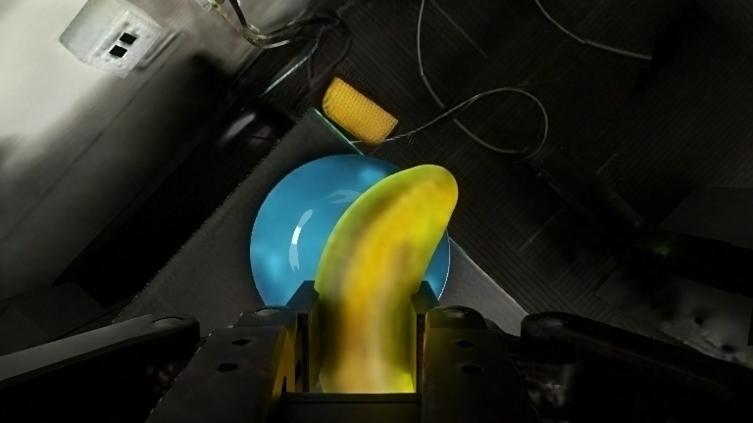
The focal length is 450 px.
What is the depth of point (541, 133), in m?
0.976
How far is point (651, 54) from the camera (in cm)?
96.8
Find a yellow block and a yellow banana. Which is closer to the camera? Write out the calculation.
Yellow block: pixel (376, 118), depth: about 89.7 cm
Yellow banana: pixel (355, 337), depth: about 11.3 cm
Depths: 11.3 < 89.7
Closer to the camera: yellow banana
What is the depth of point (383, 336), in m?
0.114
